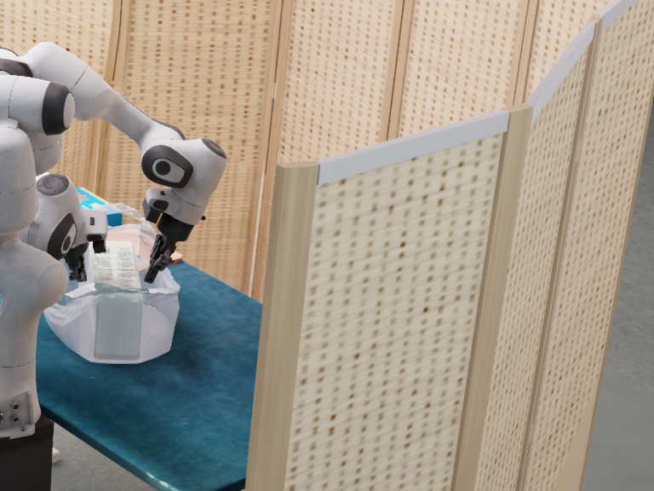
Judging by eye, point (413, 100) is 5.0 meters from the camera.
The camera depth at point (315, 205) is 2.8 meters.
The camera depth at point (421, 379) is 3.1 meters.
Measured point to point, point (37, 365) and point (338, 83) are 1.4 meters apart.
In this image, the depth of point (575, 229) is roughly 3.8 meters.
Measured from the camera, the farther of point (278, 459) and point (338, 83) is point (338, 83).
The real-world distance between point (315, 205) and point (575, 229) is approximately 1.1 meters.
From where the picture was taken, point (37, 365) is about 4.2 meters away.
